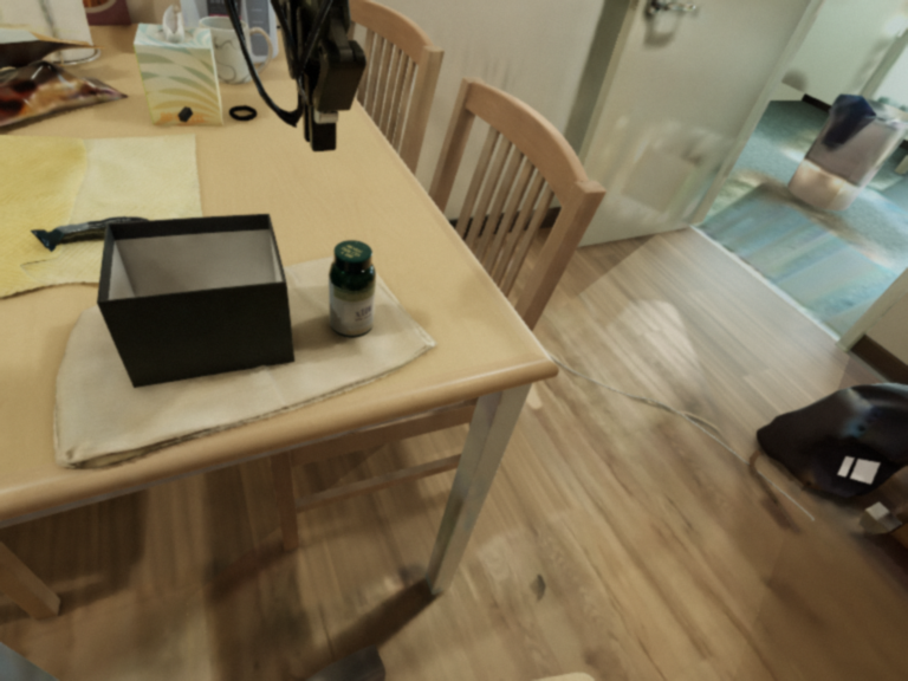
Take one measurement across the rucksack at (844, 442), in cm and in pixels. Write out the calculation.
Real size ≈ 30.4 cm
Opposite edges: (825, 396), (866, 494)
Size in the image = √((866 − 825)² + (494 − 396)²) = 106 px
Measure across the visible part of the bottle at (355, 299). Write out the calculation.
Real size ≈ 5.0 cm
Opposite edges: (328, 299), (374, 299)
Size in the image = 374 − 328 = 46 px
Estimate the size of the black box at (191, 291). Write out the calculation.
Real size ≈ 16.2 cm
Opposite edges: (180, 218), (205, 375)
Size in the image = √((205 − 180)² + (375 − 218)²) = 159 px
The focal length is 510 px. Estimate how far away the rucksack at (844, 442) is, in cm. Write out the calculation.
Depth = focal length × real size / size in the image = 510 × 30.4 / 106 = 146.3 cm
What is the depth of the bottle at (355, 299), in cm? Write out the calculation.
Depth = focal length × real size / size in the image = 510 × 5.0 / 46 = 55.4 cm
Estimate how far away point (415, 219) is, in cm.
80.4
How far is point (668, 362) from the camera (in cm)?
183.6
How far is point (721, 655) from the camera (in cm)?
114.7
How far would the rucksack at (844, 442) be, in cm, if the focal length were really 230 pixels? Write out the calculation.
Depth = focal length × real size / size in the image = 230 × 30.4 / 106 = 66.0 cm
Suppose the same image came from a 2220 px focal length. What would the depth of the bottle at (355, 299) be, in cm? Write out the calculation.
Depth = focal length × real size / size in the image = 2220 × 5.0 / 46 = 241.3 cm
